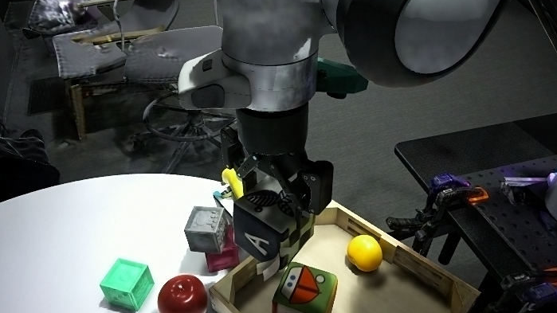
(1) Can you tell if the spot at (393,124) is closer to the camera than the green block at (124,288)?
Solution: No
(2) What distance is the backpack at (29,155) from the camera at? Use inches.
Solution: 78 in
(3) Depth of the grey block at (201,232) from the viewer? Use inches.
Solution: 24 in
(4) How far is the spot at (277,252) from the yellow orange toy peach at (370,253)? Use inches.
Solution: 9 in
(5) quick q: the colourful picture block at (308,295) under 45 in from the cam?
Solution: Yes
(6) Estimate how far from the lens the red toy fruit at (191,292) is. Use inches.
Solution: 22 in
